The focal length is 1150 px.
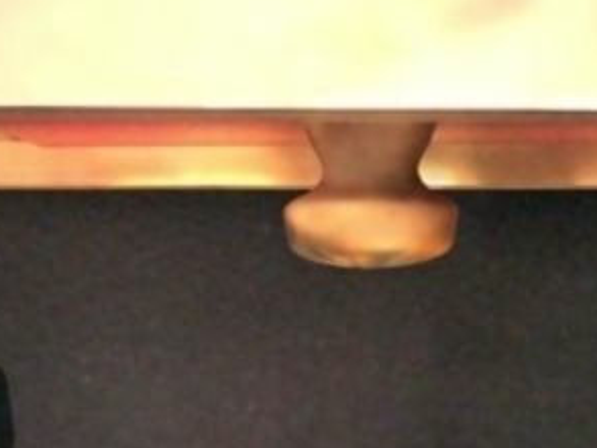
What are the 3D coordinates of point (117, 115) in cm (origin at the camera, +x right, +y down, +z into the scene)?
(-1.7, -1.0, 11.2)

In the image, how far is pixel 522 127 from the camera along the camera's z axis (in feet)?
0.58

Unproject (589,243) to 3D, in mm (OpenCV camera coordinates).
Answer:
(55, 4, 215)

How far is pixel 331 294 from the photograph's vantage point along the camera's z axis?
0.21 metres

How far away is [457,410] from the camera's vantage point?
0.21 metres

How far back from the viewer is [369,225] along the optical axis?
14.8 centimetres

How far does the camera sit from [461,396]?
0.21 meters

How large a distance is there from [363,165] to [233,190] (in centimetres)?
6.6

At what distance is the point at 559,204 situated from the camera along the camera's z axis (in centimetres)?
21.5

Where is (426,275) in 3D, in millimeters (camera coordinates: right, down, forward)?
(24, 10, 215)

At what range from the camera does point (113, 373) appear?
215 millimetres

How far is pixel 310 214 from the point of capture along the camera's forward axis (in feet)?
0.50

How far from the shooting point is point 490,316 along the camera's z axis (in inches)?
8.43

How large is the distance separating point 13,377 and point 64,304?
17 millimetres
